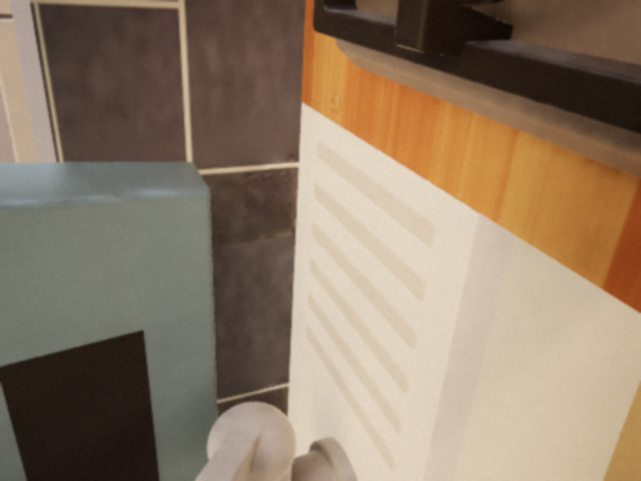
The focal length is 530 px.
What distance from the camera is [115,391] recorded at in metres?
0.208

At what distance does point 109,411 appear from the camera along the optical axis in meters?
0.211

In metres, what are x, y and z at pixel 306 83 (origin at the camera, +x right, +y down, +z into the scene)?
(-0.006, -0.065, 0.222)

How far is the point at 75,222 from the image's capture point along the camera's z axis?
174 mm

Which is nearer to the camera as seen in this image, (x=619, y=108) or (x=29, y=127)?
(x=619, y=108)

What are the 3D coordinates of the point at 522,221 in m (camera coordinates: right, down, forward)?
(0.044, -0.004, 0.117)

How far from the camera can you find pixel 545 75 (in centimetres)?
7.9

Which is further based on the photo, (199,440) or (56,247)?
(199,440)

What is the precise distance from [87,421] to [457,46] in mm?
192

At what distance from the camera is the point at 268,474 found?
19.2cm

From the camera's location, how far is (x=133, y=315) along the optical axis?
0.199 meters

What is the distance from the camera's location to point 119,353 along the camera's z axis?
0.663 feet

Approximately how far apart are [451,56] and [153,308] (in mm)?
148

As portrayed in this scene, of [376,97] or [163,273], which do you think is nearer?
[376,97]

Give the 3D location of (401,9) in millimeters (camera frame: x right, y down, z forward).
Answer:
(14, -41, 95)

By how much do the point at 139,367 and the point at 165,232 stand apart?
58 millimetres

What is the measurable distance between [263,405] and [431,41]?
157 millimetres

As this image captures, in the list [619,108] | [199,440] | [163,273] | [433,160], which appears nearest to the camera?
[619,108]

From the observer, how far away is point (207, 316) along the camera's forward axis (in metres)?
0.216

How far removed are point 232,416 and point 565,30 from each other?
0.554 feet

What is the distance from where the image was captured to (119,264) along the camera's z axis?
0.188 metres

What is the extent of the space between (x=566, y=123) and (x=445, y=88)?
35 millimetres

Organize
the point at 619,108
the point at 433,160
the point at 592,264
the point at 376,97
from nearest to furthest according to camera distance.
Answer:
the point at 619,108 → the point at 592,264 → the point at 433,160 → the point at 376,97
